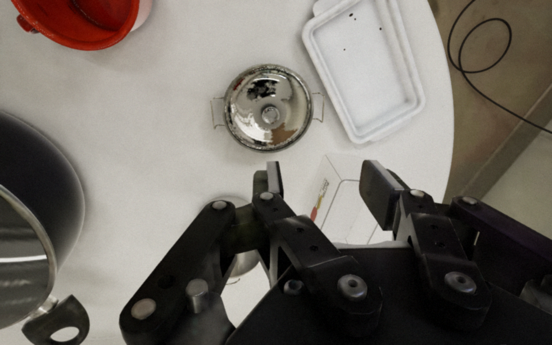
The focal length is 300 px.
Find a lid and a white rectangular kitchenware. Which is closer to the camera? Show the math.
Lid: pixel (251, 116), depth ≈ 32.3 cm
White rectangular kitchenware: pixel (386, 79), depth ≈ 36.7 cm
Compare the depths: 32.3 < 36.7
Closer: lid
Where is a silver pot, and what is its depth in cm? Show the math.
Pixel: (245, 146)
Opposite edges: (236, 76), (296, 142)
Apparent size = √((296 - 236)² + (142 - 76)²) = 89 px
Actual size ≈ 10.0 cm
Depth = focal length × actual size / apparent size = 300 × 10.0 / 89 = 33.7 cm
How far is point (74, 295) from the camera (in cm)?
47.3
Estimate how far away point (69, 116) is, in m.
0.34
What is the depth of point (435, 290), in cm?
7.0
